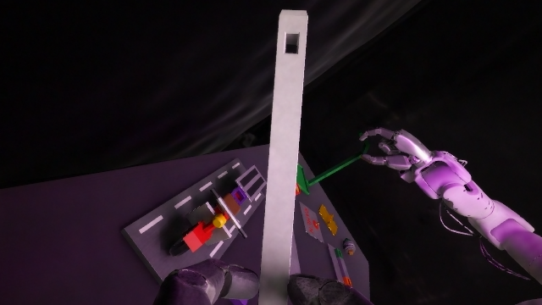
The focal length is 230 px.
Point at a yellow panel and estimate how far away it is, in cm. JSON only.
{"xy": [329, 220], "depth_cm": 80.6}
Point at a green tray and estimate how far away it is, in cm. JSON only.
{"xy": [301, 180], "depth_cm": 82.4}
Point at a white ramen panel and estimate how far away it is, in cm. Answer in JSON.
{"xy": [310, 219], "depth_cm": 70.7}
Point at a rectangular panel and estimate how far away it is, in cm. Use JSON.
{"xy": [344, 273], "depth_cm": 65.4}
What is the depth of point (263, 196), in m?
0.541
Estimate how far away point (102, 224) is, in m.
0.252
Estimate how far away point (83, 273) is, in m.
0.217
